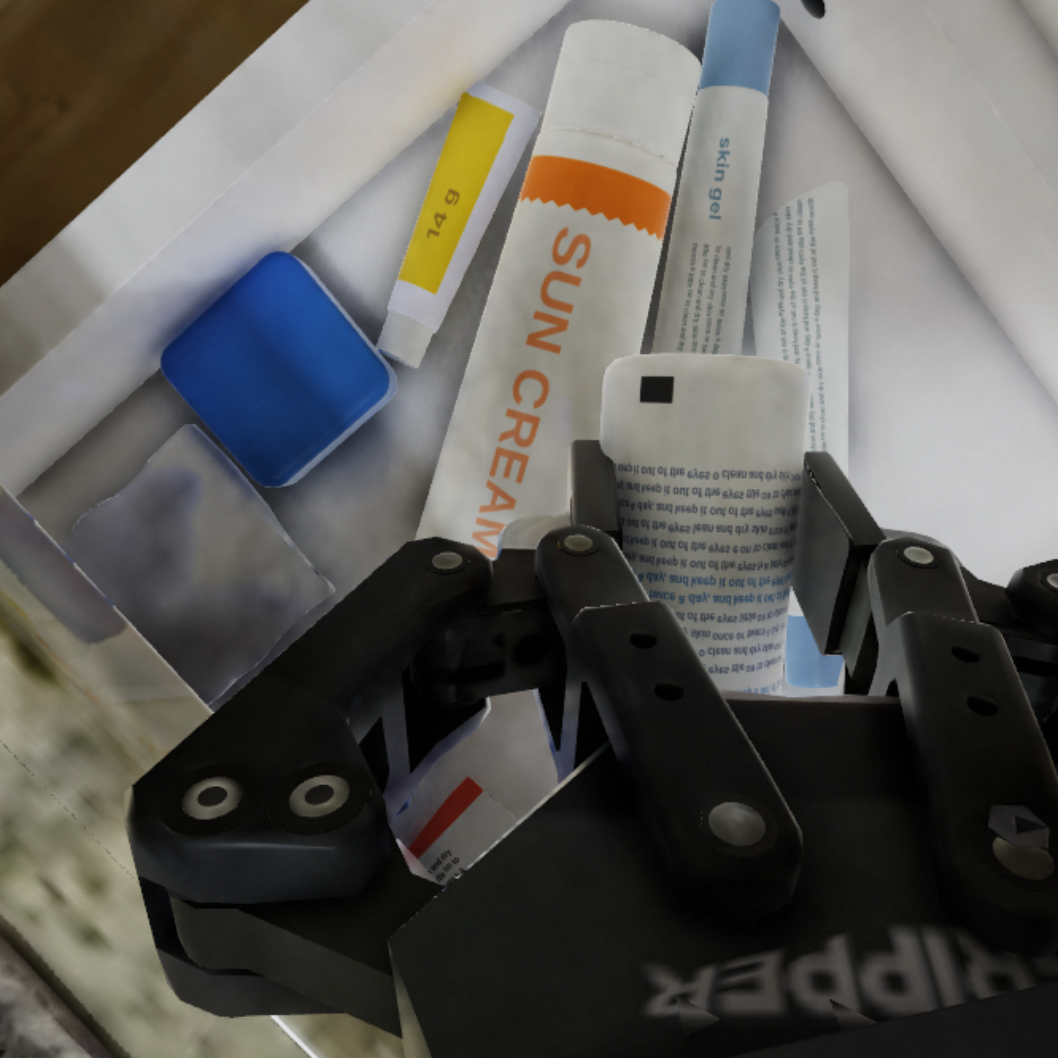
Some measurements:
Before I go further, how long is the yellow tube at (x=445, y=221)? (in centimeters)

6.2 centimeters

Could you tell me whether the blue box at (x=301, y=359) would fit into a gap 9 centimeters wide? Return a boolean.

true

I'd like the distance from the camera to the skin gel tube at (x=725, y=248). (in centimeters)

22.0 centimeters

width of the yellow tube at (x=445, y=221)? (in centimeters)

1.7 centimeters

